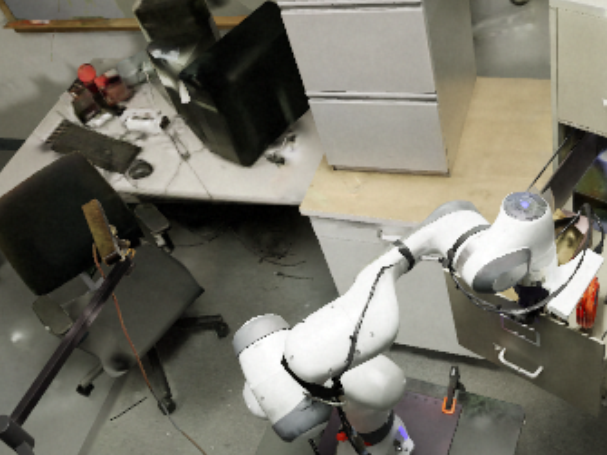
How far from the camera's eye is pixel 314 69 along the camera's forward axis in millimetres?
2145

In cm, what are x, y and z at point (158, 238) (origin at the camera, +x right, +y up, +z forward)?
(-56.1, -4.2, 301.0)

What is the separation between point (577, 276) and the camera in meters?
1.339

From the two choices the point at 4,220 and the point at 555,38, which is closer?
the point at 555,38

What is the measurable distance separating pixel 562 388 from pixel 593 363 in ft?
0.585

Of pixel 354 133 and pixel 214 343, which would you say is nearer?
pixel 354 133

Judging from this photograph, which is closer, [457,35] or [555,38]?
[555,38]

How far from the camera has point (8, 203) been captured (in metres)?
2.647

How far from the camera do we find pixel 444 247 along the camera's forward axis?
1.312m

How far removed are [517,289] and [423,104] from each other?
848 mm

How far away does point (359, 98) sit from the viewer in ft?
7.201

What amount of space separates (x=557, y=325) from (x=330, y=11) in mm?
979

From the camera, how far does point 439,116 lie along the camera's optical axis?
2139 millimetres

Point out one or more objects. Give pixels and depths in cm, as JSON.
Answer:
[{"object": "keyboard", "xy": [118, 164], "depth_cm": 302.0}, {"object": "filing cabinet", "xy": [377, 58], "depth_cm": 204.5}, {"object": "counter drawer", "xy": [354, 231], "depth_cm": 244.4}]

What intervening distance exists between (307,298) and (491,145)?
121.9 cm

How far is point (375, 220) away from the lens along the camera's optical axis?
91.55 inches

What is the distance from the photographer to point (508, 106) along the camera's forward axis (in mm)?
2473

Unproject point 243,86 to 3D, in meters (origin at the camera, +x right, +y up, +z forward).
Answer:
(-0.205, 0.485, 2.668)
